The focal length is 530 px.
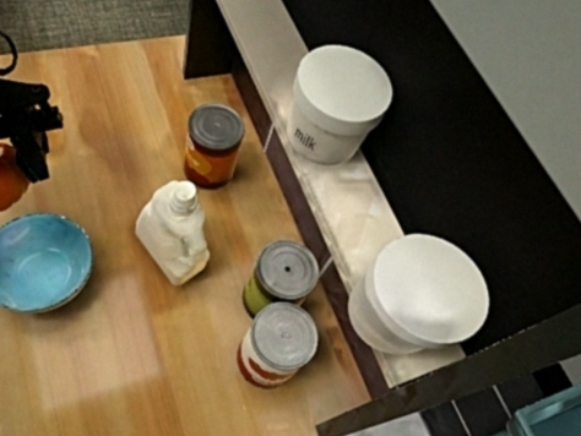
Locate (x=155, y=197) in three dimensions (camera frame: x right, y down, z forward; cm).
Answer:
(-9.0, -1.3, 34.7)

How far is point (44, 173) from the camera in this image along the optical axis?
1.076 ft

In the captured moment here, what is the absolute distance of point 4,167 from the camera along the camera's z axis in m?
0.312

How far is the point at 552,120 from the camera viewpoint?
5.70 inches

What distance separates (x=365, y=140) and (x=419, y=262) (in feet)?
0.380

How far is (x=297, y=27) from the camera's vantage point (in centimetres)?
36.8

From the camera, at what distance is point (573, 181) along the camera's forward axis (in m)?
0.143

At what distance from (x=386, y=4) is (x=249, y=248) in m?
0.215

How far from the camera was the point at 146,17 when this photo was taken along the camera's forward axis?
1287 millimetres

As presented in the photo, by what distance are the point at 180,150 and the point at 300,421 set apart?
24.1 cm

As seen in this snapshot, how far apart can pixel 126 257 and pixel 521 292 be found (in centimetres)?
27.5

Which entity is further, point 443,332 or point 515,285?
point 515,285

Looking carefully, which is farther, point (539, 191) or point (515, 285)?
point (515, 285)

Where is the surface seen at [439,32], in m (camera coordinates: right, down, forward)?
(0.071, -0.089, 0.254)

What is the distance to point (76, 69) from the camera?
46.8 centimetres

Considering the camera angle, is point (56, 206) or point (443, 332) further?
point (56, 206)

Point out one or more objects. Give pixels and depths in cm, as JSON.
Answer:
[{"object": "bowl", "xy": [31, 268], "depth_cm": 37.1}, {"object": "white bottle", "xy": [153, 227], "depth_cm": 36.1}, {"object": "white tub", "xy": [413, 301], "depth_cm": 23.0}, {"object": "white container", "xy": [341, 97], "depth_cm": 28.0}, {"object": "green can", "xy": [293, 281], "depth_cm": 35.2}]

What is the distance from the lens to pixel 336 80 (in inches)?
11.21
